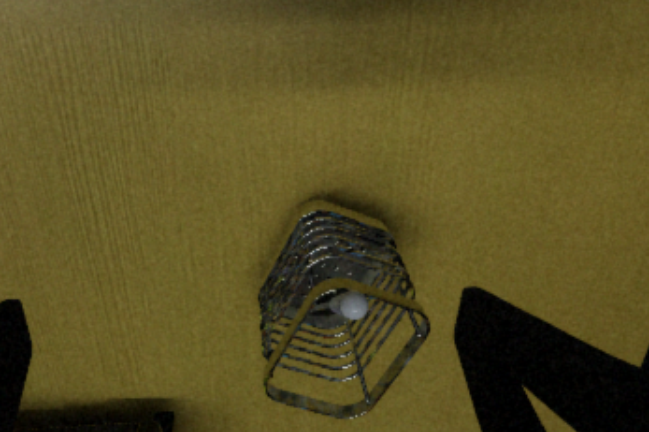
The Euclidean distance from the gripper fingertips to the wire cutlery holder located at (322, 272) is 0.309 m.
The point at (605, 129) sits 0.364 m from the gripper's fingertips.
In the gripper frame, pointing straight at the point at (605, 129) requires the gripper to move down.
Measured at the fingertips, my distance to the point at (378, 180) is 0.292 m.
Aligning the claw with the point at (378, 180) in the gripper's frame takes 0.101 m right and 0.105 m down.
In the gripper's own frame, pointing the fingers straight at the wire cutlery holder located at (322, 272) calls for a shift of 0.064 m right and 0.179 m down.
